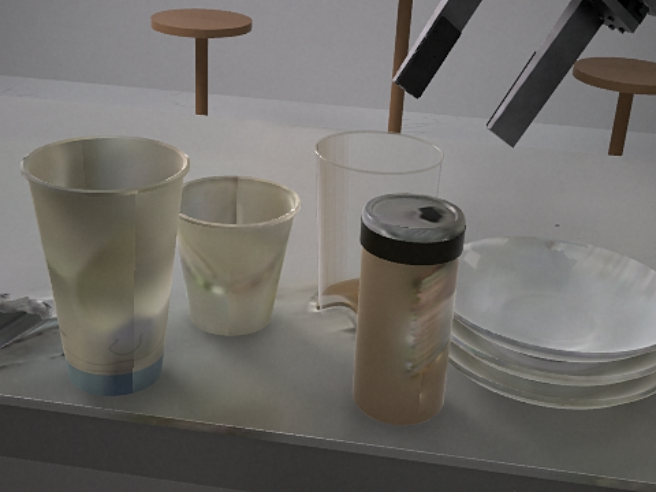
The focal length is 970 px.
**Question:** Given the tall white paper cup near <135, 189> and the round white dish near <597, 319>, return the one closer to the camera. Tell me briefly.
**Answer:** The tall white paper cup, I think.

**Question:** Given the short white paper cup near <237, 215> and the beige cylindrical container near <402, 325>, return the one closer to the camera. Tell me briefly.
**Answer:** The beige cylindrical container, I think.

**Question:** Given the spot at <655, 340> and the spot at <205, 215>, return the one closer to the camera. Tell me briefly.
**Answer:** The spot at <655, 340>, I think.

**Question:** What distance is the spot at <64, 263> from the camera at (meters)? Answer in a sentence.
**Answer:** The spot at <64, 263> sits about 0.530 meters away.

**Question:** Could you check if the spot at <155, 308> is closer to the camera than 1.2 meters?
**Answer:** Yes

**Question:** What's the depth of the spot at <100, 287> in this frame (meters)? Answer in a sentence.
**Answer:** Its depth is about 0.532 meters.

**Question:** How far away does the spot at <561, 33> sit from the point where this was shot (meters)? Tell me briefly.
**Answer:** 0.548 meters from the camera.

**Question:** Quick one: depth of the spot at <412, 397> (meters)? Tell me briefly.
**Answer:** 0.549 meters or so.

